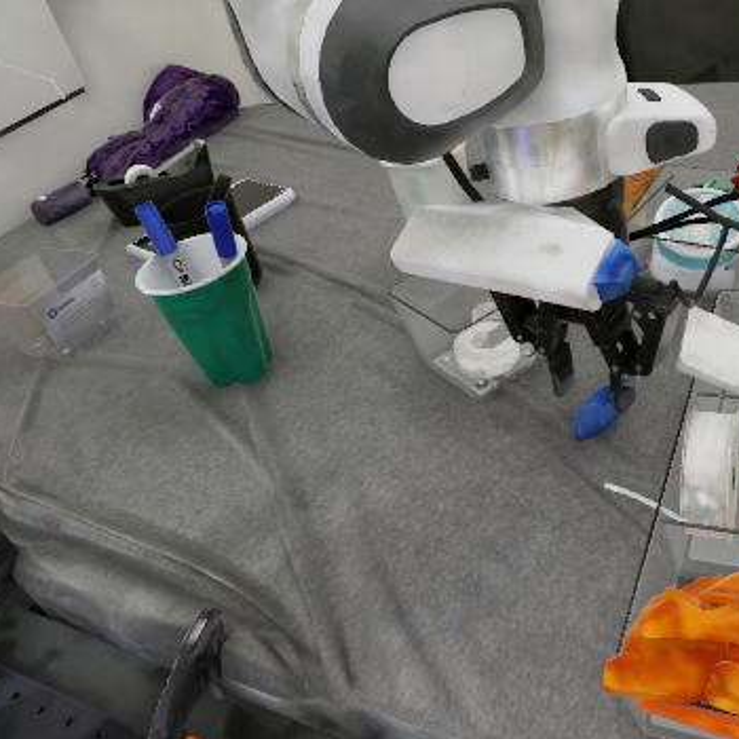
Q: Judging by the image, how wide do you think the clear plastic box at pixel (58, 305) is, in inches? A rough figure will do. Digits only.
A: 5
Q: Can you see whether the clear plastic box at pixel (58, 305) or the green cup at pixel (224, 300) is farther from the camera?
A: clear plastic box
Q: Need depth of the purple umbrella at pixel (167, 104) from the camera. In inches, please. A rough figure will do. Digits only.
A: 51
